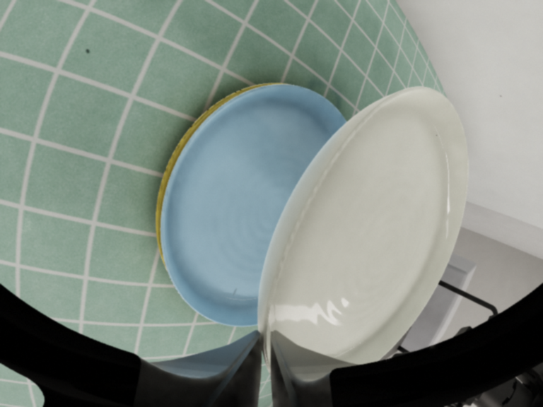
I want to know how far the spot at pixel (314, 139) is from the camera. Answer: About 21.1 centimeters
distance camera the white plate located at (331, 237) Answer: About 11.4 centimeters
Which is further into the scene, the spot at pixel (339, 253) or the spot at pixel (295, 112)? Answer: The spot at pixel (295, 112)
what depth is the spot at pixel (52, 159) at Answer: About 11.3 centimeters
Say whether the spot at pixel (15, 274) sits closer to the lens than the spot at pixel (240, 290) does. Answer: Yes
